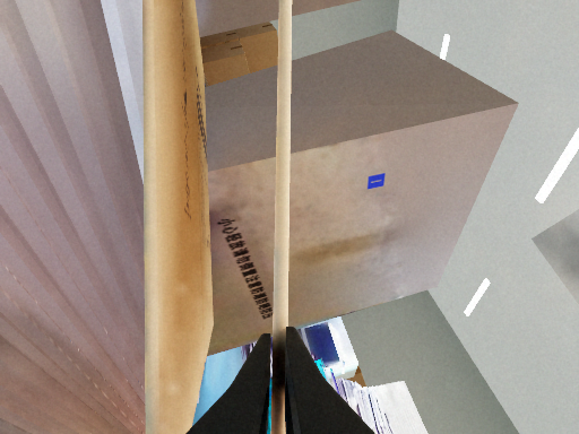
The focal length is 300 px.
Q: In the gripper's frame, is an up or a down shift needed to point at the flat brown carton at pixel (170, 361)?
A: down
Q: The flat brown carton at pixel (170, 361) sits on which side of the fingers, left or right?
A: left
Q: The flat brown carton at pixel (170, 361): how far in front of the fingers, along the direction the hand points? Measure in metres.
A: approx. 0.016 m
